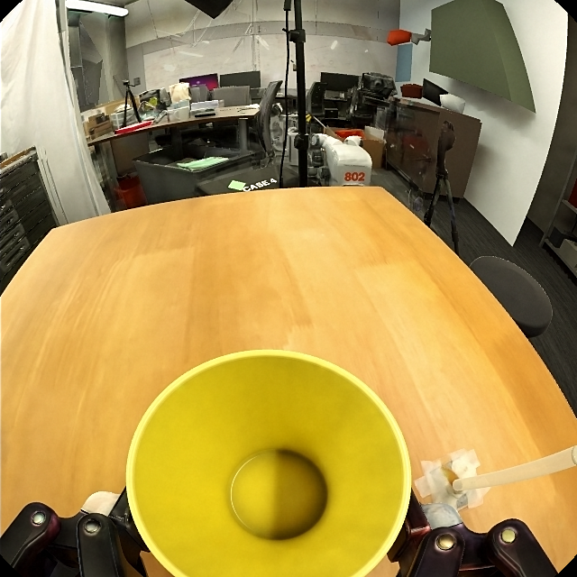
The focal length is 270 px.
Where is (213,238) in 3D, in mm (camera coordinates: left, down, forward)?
(85, -56, 294)

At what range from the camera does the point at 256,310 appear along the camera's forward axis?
213 mm

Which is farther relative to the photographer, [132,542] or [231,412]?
[231,412]

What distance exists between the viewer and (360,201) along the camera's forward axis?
1.230ft

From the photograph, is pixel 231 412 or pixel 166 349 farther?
pixel 166 349

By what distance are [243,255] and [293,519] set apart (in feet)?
0.752

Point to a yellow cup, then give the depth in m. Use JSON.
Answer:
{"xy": [244, 488], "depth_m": 0.113}

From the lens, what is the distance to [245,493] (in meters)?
0.110

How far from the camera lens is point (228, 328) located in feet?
0.652

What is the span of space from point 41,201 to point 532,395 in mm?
1700

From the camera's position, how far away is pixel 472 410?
0.466ft

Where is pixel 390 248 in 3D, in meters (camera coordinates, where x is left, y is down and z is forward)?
(-0.113, -0.044, 0.283)

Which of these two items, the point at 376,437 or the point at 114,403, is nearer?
the point at 376,437

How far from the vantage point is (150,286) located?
0.233 m

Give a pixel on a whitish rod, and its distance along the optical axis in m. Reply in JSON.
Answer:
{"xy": [520, 474], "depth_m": 0.061}

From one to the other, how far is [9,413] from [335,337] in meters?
0.281

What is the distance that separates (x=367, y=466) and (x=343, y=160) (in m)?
1.598

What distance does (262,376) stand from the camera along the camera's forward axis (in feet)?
0.297

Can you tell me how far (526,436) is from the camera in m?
0.118
